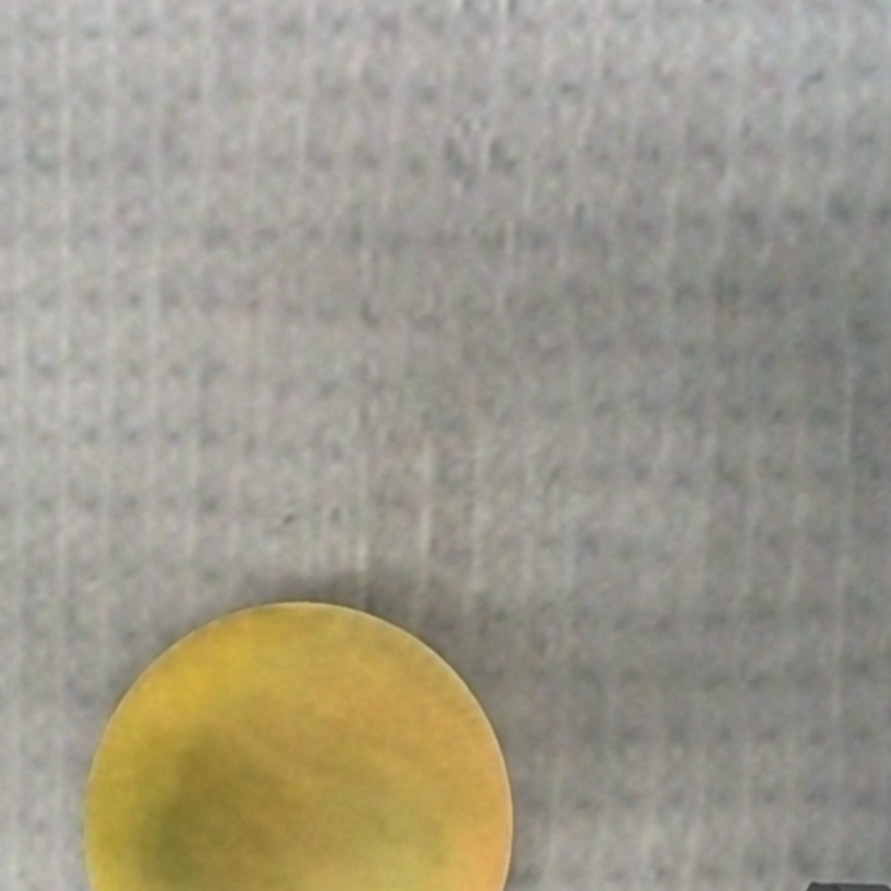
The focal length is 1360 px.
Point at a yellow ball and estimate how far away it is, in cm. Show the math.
Pixel: (234, 811)
Edge pixels: (84, 825), (512, 825)
Size in pixels = 512 - 84 = 428 px
True size ≈ 5.9 cm
Depth = focal length × true size / size in pixels = 1360 × 5.9 / 428 = 18.7 cm
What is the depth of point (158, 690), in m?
0.190
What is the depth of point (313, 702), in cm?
18.0
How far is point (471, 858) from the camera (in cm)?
18.2
